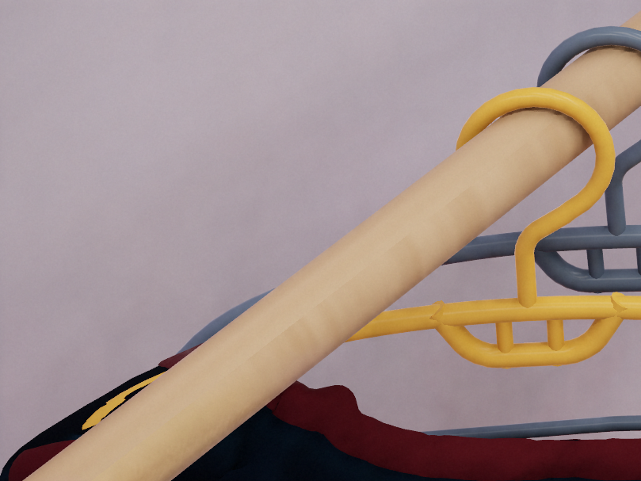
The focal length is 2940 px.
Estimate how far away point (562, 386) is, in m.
1.372
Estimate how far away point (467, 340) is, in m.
1.037
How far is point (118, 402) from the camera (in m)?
1.057
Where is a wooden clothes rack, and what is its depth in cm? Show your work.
Location: (257, 372)
Edge pixels: (271, 290), (323, 358)
Size in pixels = √((323 − 271)² + (358 − 290)²) = 86 px
Real size ≈ 2.6 cm
Depth = focal length × real size ÷ size in pixels = 2940 × 2.6 ÷ 86 = 88.9 cm
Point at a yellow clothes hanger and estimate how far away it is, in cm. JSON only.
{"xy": [635, 308], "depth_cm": 102.6}
